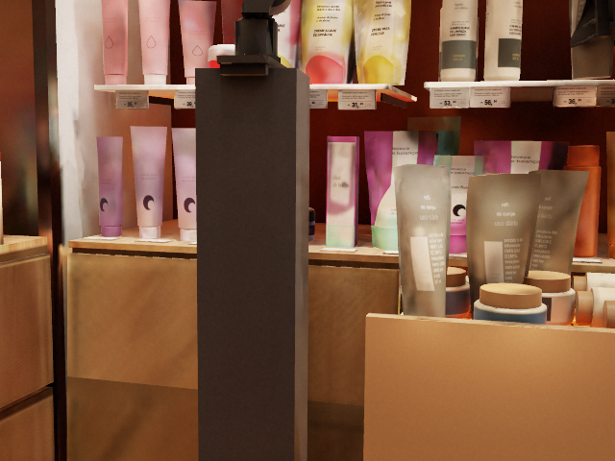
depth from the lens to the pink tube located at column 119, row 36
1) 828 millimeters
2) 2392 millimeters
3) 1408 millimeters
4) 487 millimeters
3
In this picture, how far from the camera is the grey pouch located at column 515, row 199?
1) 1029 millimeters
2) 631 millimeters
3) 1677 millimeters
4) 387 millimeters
1
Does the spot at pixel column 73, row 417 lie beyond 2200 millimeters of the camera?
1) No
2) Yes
1
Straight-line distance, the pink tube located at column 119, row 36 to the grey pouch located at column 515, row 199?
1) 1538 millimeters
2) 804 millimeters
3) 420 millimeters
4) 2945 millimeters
2
